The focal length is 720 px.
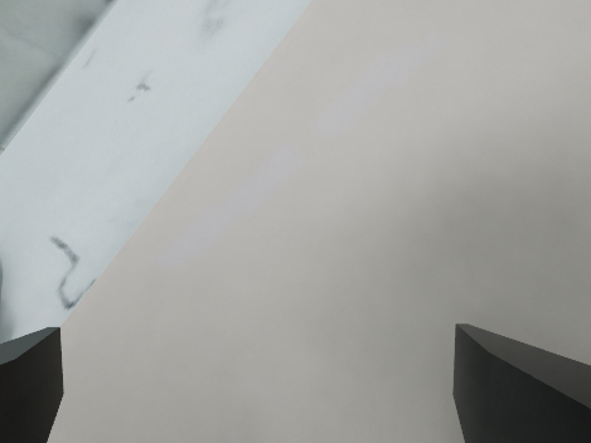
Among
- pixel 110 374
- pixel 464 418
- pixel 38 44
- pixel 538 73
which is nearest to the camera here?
pixel 464 418

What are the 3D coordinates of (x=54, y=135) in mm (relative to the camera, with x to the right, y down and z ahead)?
(-122, -44, 363)

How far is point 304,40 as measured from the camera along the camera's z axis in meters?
0.22

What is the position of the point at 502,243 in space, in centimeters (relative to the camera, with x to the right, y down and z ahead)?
(3.9, 0.4, 13.8)

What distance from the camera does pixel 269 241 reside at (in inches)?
7.18

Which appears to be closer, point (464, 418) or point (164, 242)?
point (464, 418)

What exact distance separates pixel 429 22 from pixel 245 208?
0.227ft

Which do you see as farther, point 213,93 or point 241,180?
point 213,93

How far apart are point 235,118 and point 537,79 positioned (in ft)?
0.33

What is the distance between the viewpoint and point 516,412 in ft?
0.24

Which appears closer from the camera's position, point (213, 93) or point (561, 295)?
point (561, 295)

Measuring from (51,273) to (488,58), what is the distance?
0.646 feet

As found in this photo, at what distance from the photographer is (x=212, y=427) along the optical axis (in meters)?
0.16

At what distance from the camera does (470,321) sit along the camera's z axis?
13.4 centimetres

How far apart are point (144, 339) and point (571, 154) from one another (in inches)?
4.64

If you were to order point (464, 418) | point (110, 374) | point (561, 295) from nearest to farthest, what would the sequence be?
point (464, 418) < point (561, 295) < point (110, 374)

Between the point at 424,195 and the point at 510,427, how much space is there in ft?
0.28

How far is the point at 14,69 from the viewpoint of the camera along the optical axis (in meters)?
0.39

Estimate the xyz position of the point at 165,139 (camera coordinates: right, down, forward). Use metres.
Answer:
(-0.051, -0.033, 0.284)

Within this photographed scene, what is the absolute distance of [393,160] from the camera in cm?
16.8

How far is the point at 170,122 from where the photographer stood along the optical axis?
0.29 meters

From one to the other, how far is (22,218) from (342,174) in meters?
0.21

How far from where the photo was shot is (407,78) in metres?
0.18
